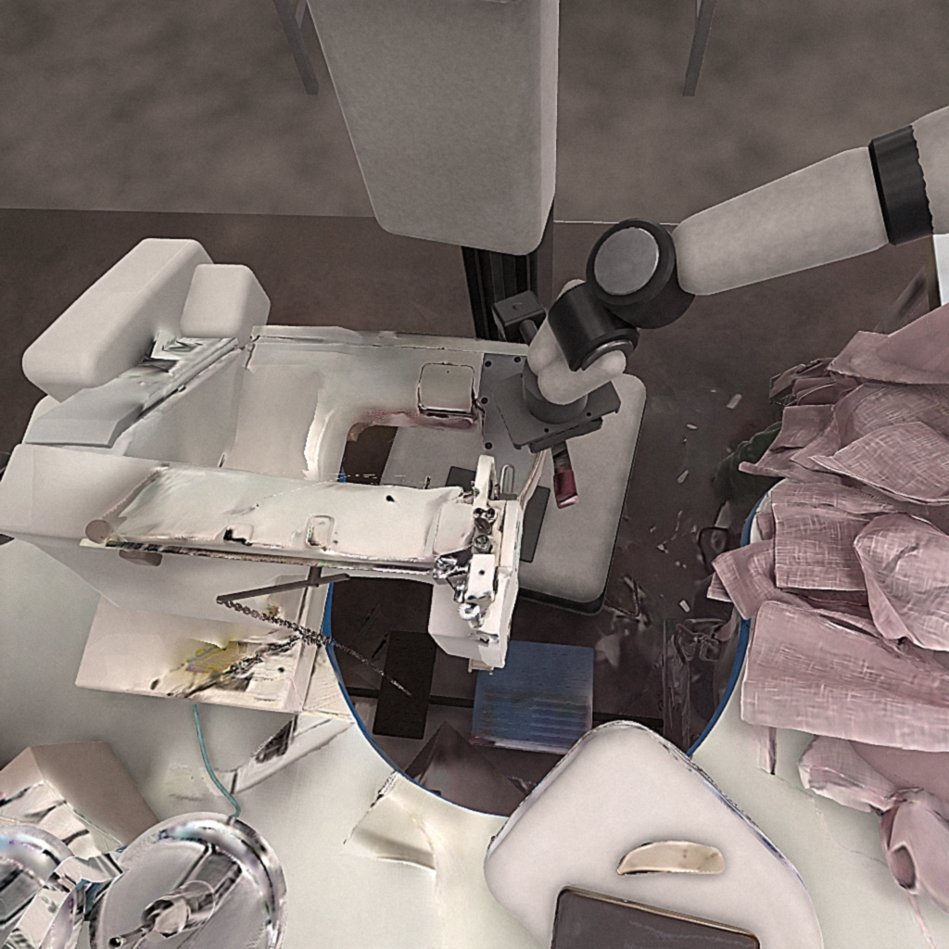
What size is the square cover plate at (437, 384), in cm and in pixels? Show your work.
Actual size: about 6.4 cm
Edges: (419, 384), (473, 388)
Size in pixels = sqrt((473 - 419)^2 + (388 - 384)^2) = 54 px
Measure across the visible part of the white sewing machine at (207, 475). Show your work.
Actual size: about 43.6 cm
Edges: (25, 443), (522, 532)
Size in pixels = sqrt((522 - 25)^2 + (532 - 443)^2) = 505 px
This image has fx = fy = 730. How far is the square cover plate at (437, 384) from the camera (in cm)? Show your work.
Depth = focal length * actual size / size in pixels = 730 * 6.4 / 54 = 86.5 cm
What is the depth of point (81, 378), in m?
0.715
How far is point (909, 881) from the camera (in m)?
0.630
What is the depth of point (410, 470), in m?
1.436
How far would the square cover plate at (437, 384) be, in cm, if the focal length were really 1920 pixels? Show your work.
Depth = focal length * actual size / size in pixels = 1920 * 6.4 / 54 = 227.6 cm
